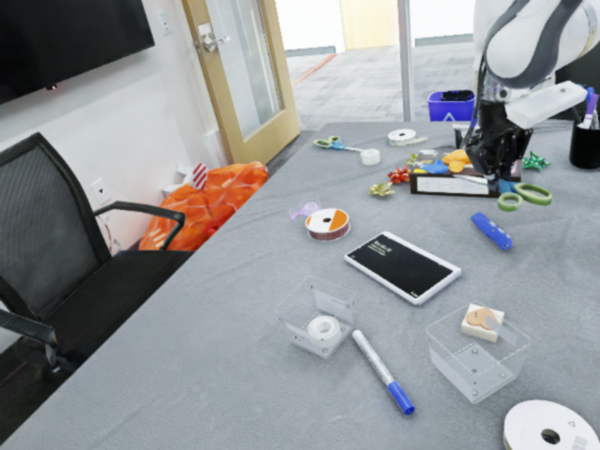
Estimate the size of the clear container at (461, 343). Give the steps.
Physical size ≈ 11.4 cm
Opposite edges: (446, 377), (504, 319)
Apparent size = √((504 − 446)² + (377 − 319)²) = 82 px
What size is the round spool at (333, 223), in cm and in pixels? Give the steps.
Physical size ≈ 9.3 cm
Opposite edges: (307, 228), (348, 221)
Apparent size = √((348 − 307)² + (228 − 221)²) = 42 px
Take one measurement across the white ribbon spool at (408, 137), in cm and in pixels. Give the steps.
Physical size ≈ 11.8 cm
Opposite edges: (388, 137), (428, 137)
Apparent size = 428 − 388 = 40 px
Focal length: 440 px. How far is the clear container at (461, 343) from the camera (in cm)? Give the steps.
Depth = focal length × physical size / apparent size = 440 × 11.4 / 82 = 61.2 cm
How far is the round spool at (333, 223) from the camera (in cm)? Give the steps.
Depth = focal length × physical size / apparent size = 440 × 9.3 / 42 = 97.4 cm
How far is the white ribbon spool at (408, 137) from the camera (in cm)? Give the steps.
Depth = focal length × physical size / apparent size = 440 × 11.8 / 40 = 129.8 cm
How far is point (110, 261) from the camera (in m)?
1.589
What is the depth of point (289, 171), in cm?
131.2
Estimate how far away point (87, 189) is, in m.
2.095
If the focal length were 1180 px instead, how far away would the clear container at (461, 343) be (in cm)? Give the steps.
Depth = focal length × physical size / apparent size = 1180 × 11.4 / 82 = 164.0 cm
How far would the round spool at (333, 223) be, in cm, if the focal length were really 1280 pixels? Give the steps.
Depth = focal length × physical size / apparent size = 1280 × 9.3 / 42 = 283.4 cm
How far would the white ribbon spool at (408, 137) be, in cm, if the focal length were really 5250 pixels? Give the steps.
Depth = focal length × physical size / apparent size = 5250 × 11.8 / 40 = 1548.8 cm
